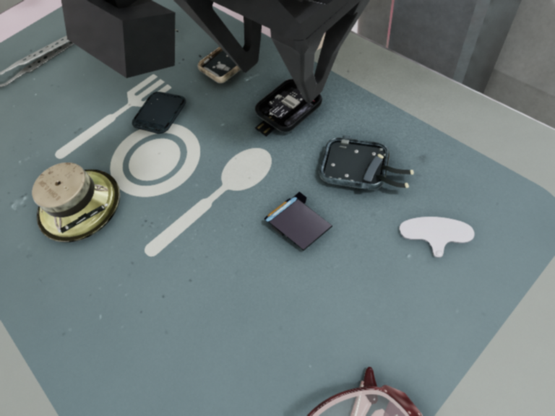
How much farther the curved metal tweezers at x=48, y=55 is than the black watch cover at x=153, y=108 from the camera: 2.1 inches.
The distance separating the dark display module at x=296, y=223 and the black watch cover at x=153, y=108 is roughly 6.4 inches.
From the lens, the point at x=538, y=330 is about 8.7 inches away.
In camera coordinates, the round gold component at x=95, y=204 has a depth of 11.2 inches.
